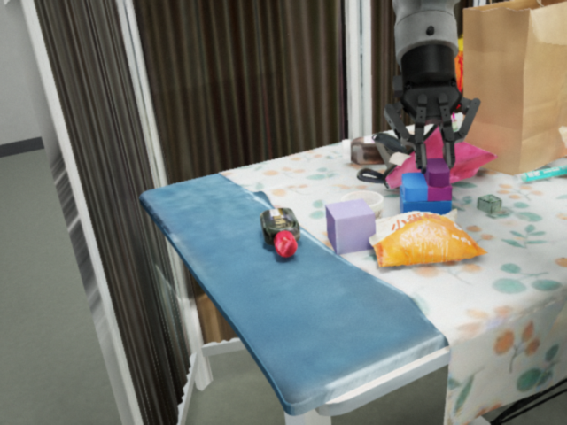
From the lens, the purple cube at (345, 235) is about six hundred eighty-six millimetres away.
Of the spot at pixel (479, 154) and the purple toy brick at (435, 183), the one sitting further away is the spot at pixel (479, 154).
In this image, the depth of the small transparent greenish cube at (485, 202) is roughly seven hundred fifty-eight millimetres.
Relative to the camera, the black bottle at (283, 218) sits at a depth of seven hundred forty-one millimetres.
The teal tube at (539, 176) appears at a camera distance of eight hundred forty-four millimetres.
Checking the spot at pixel (198, 257) against the spot at pixel (507, 98), the farther from the camera turns out to be the spot at pixel (507, 98).
The camera is separated from the spot at pixel (519, 379) by six hundred twelve millimetres.
The camera sees the spot at pixel (245, 224) at a depth of eight hundred eight millimetres.
